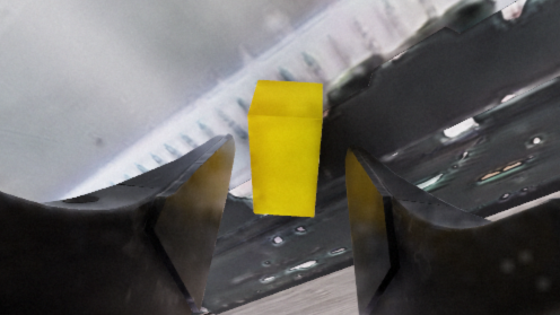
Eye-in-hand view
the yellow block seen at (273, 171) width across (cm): 2.5
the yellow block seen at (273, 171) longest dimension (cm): 5.4
